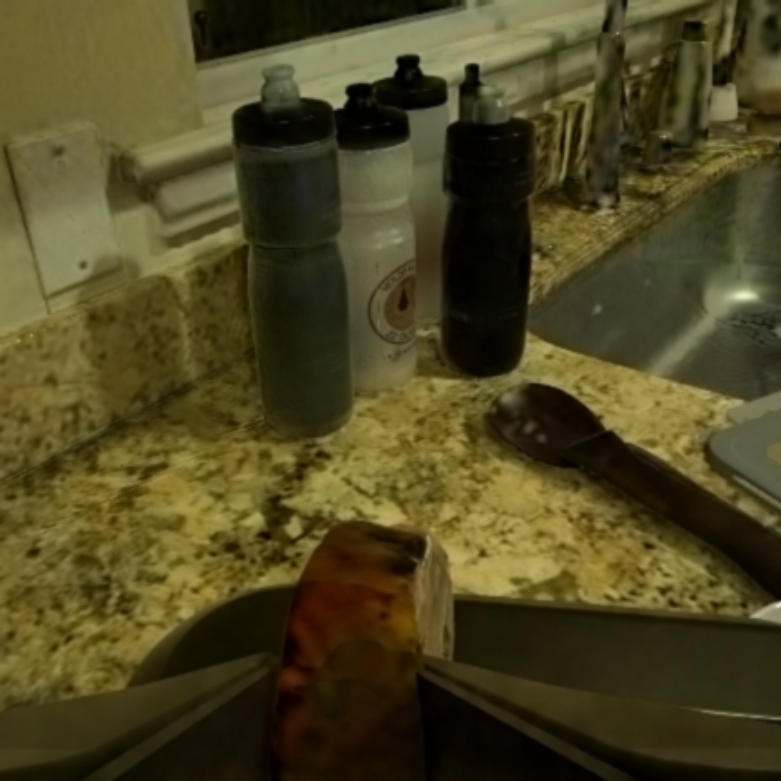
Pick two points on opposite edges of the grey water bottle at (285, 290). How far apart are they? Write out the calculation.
True span ≈ 6.8 cm
Endpoints: (249, 294), (346, 286)
Span in the image = √((346 - 249)² + (294 - 286)²) = 97 px
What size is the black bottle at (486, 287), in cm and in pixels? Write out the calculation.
True span ≈ 17.7 cm
Endpoints: (484, 377), (489, 161)
Span in the image = √((489 - 484)² + (377 - 161)²) = 216 px
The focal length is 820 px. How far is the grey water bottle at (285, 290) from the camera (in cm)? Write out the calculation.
Depth = focal length × true span / span in the image = 820 × 6.8 / 97 = 57.5 cm
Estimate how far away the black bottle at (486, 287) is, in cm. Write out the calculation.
Depth = focal length × true span / span in the image = 820 × 17.7 / 216 = 67.2 cm
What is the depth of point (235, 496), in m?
0.566
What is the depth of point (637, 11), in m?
1.143
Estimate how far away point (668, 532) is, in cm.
50.6
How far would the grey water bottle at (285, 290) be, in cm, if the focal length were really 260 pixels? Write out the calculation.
Depth = focal length × true span / span in the image = 260 × 6.8 / 97 = 18.2 cm
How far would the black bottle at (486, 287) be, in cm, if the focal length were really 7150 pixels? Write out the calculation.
Depth = focal length × true span / span in the image = 7150 × 17.7 / 216 = 585.9 cm
